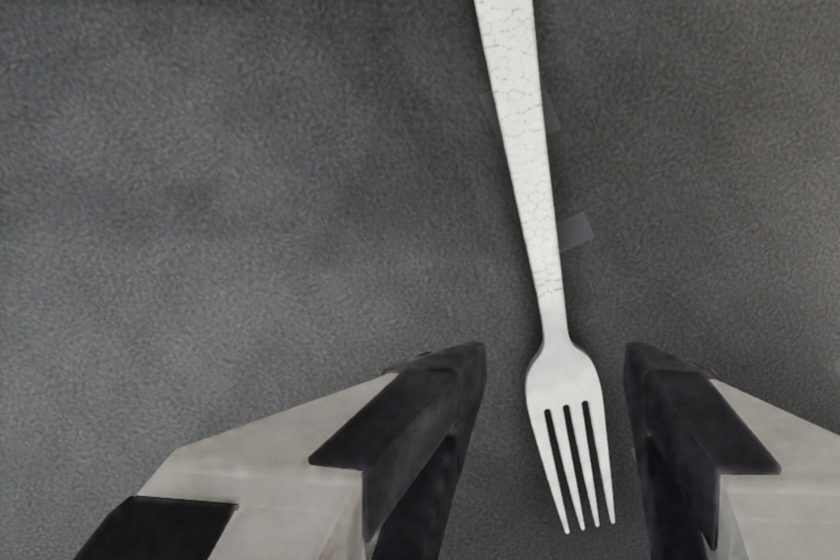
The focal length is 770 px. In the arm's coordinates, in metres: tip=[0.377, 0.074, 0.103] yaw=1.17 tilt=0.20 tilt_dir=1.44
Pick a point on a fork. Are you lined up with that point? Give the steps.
Fork: pixel (566, 383)
Spot straight below the gripper: (499, 218)
Gap right in the image: about 0.023 m
Gap up in the image: about -0.061 m
Image right, in the arm's axes = (cos(yaw), sin(yaw)) = (cos(1.17), sin(1.17)) = (0.390, 0.921)
Image up, in the arm's axes = (-sin(yaw), cos(yaw)) = (-0.921, 0.390)
Move = gap right * image right + gap up * image up = 0.023 * (0.390, 0.921) + (-0.061) * (-0.921, 0.390) = (0.065, -0.003) m
Target = tip + move = (0.377, 0.074) + (0.065, -0.003) = (0.442, 0.071) m
Distance to move = sqrt(0.065^2 + (-0.003)^2) = 0.065 m
Lined up (within 0.02 m)? 0.065 >= 0.02, so no
